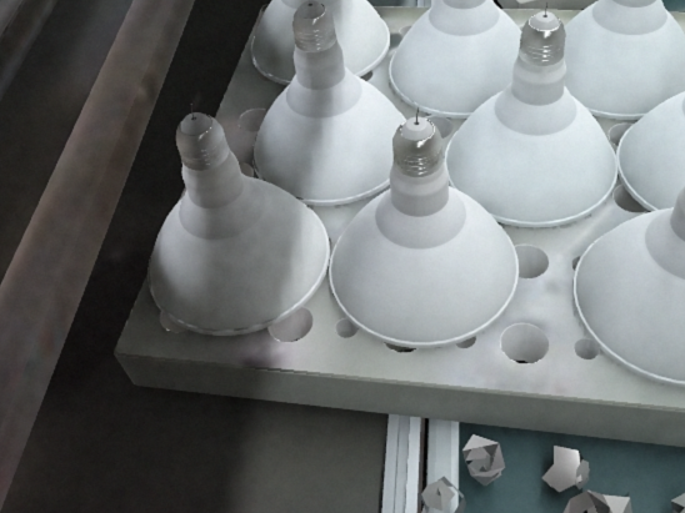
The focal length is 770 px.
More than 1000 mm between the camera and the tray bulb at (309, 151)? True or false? False.
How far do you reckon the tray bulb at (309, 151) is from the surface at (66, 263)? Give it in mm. 170 mm.
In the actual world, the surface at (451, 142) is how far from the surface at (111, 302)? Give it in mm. 272 mm.
